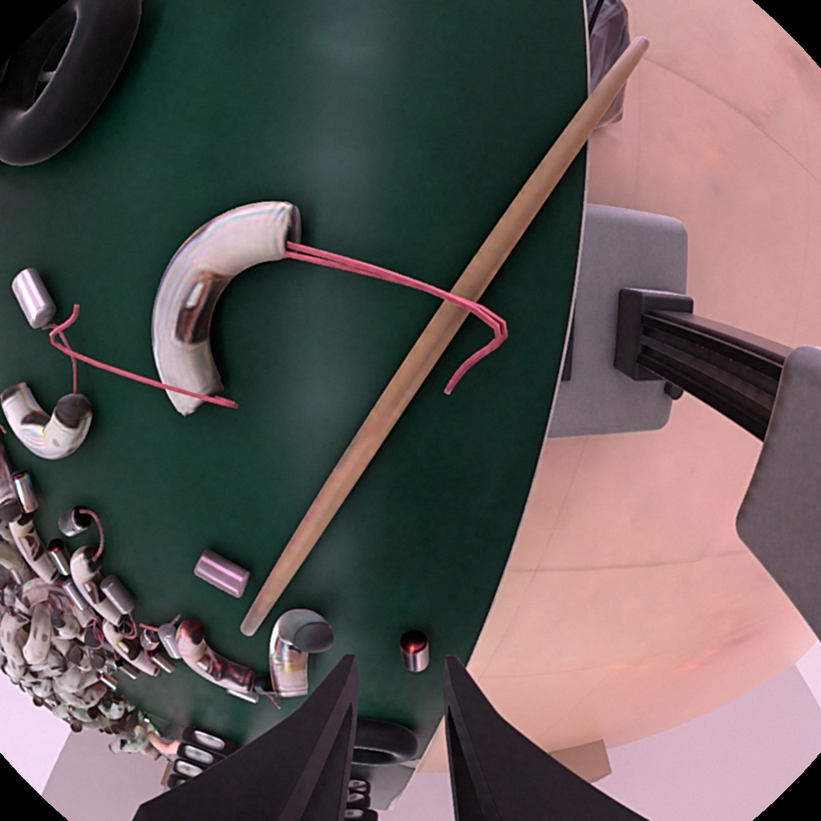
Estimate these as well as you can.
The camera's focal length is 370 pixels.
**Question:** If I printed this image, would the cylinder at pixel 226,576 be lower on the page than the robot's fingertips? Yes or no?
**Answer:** no

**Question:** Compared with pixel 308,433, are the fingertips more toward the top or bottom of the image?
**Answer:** bottom

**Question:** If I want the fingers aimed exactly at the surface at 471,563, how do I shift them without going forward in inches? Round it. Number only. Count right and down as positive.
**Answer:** [1, -1]

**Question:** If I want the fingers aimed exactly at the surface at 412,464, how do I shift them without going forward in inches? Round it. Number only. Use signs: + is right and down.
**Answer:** [0, -2]

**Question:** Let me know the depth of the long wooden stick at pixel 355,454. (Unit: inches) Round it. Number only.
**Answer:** 4

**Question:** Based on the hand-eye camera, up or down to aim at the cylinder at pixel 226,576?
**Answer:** up

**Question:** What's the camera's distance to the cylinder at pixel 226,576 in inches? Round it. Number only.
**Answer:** 4

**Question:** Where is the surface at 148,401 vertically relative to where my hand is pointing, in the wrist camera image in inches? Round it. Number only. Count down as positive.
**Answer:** -3

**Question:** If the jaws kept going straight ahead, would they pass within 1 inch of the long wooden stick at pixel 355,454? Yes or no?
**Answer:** no

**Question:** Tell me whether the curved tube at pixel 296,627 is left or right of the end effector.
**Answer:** left

